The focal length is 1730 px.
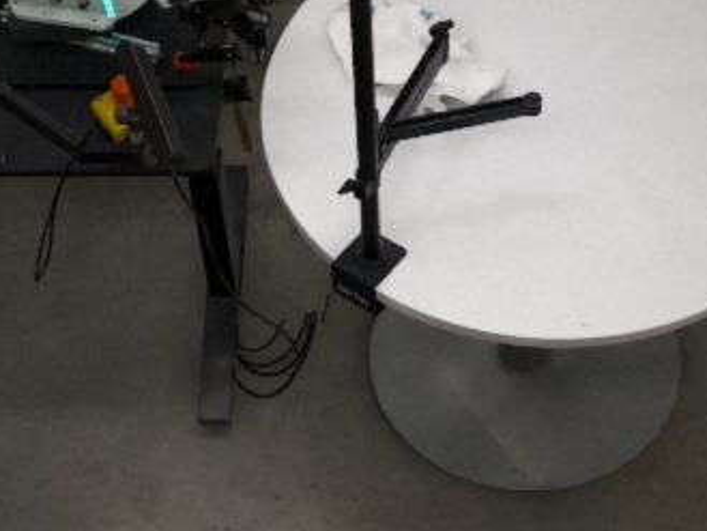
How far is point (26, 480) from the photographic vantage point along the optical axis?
3133 millimetres

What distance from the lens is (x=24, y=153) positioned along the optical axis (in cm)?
257.7

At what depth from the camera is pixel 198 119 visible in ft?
8.54

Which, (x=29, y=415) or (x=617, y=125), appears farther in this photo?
(x=29, y=415)

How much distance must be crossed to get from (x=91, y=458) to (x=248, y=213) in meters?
0.63

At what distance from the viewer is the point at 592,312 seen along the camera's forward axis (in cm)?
245.9

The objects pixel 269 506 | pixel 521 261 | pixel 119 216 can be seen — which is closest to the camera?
pixel 521 261

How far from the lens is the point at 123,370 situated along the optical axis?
327.2 cm

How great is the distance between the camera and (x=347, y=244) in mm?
2548

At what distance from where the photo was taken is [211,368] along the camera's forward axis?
319.8cm

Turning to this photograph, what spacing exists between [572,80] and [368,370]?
78.6cm

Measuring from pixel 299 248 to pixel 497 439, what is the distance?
0.59 meters

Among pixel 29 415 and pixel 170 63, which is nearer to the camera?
pixel 170 63

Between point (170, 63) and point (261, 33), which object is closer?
point (261, 33)

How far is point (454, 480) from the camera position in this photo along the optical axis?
310.9 centimetres

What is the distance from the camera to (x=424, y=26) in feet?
8.97

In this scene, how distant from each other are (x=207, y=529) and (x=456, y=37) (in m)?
0.98

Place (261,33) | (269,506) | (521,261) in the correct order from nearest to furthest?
(261,33) < (521,261) < (269,506)

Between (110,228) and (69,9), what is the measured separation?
88.4cm

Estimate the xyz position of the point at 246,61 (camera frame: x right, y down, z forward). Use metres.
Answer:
(-0.233, -0.442, 3.750)

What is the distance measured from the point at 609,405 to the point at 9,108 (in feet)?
4.43

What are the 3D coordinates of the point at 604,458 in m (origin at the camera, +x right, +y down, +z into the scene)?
(0.454, 0.349, 3.118)

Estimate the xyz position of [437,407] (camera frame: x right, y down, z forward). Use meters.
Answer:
(0.155, 0.262, 3.194)
